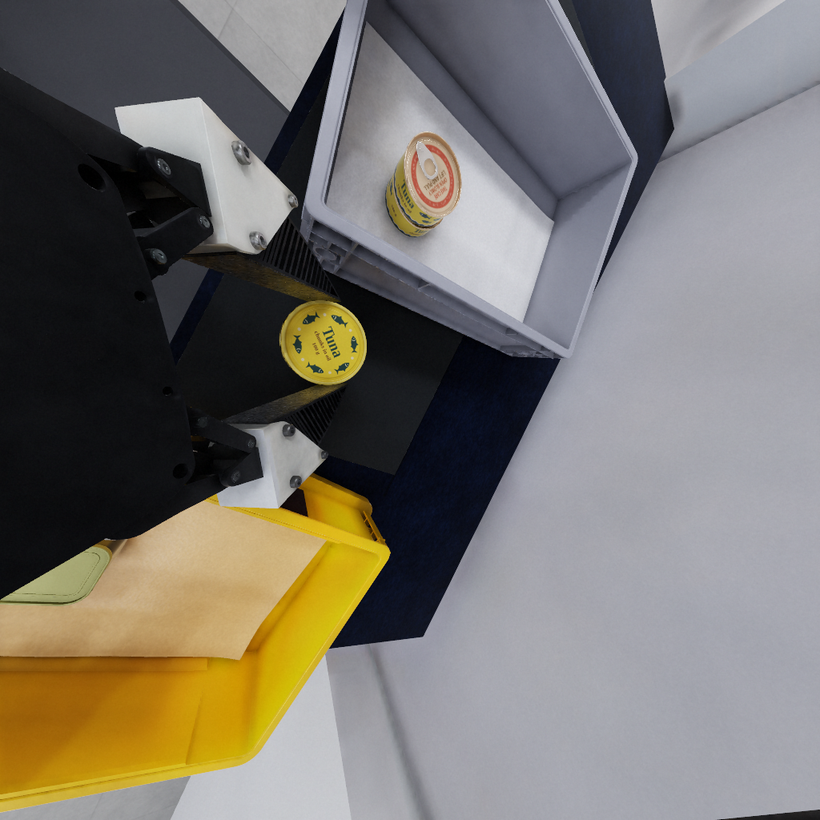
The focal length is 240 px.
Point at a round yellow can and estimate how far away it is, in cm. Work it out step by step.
Position in the image: (314, 339)
Edges: (294, 371), (352, 314)
Apparent size = sqrt((352 - 294)^2 + (371 - 314)^2) = 81 px
Real size ≈ 7.1 cm
Depth = focal length * real size / apparent size = 240 * 7.1 / 81 = 21.0 cm
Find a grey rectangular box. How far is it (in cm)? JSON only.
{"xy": [501, 89], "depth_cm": 30.6}
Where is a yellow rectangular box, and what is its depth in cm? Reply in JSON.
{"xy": [150, 699], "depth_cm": 25.9}
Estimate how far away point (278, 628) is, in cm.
35.3
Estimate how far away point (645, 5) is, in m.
0.438
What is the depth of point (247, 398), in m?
0.285
